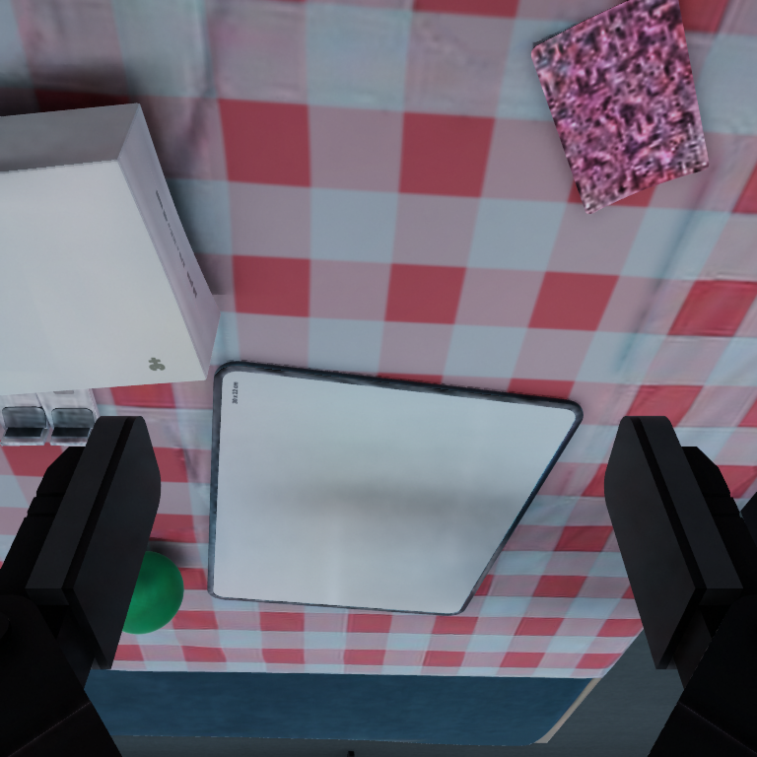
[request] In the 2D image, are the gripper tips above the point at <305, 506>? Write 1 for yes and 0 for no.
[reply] 1.
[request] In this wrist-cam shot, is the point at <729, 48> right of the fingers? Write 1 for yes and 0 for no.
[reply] 1
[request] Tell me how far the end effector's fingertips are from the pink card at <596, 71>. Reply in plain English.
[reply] Looks like 22.9 cm.
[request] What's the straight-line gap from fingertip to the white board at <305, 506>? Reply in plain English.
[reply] I'd put it at 40.8 cm.
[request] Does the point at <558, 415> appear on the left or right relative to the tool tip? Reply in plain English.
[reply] The answer is right.
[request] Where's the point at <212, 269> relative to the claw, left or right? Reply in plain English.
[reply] Looks like left.
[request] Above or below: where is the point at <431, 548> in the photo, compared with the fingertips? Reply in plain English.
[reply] The point at <431, 548> appears below the fingertips in the photo.
